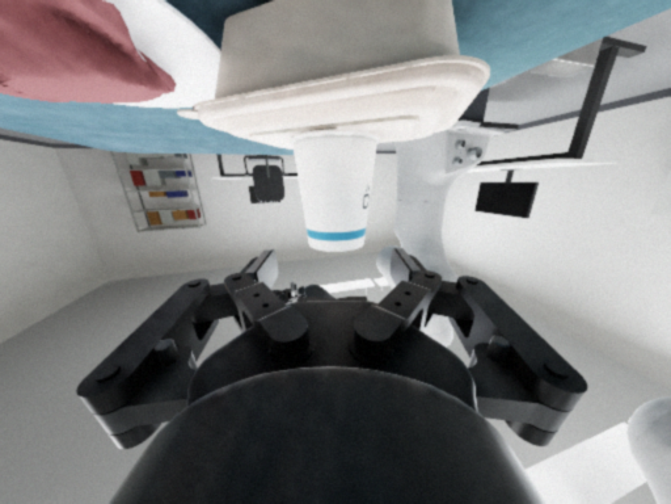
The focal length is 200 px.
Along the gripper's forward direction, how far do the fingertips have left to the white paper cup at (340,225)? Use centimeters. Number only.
0.9

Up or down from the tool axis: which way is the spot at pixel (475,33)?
up

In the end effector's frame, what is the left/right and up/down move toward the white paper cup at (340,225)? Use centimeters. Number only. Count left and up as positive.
(-0.5, +2.3)

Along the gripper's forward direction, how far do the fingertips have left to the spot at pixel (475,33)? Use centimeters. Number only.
5.4

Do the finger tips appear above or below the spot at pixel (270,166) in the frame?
below

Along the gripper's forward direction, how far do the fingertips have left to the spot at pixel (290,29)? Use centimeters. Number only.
0.6

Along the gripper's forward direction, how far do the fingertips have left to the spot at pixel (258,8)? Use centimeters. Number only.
1.9

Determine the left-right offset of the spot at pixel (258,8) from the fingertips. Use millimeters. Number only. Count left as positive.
+43

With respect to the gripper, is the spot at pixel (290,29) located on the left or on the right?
left

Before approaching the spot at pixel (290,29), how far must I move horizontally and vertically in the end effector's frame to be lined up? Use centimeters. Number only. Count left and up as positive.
(+2.3, +13.4)

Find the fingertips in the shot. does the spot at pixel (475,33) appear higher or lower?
higher

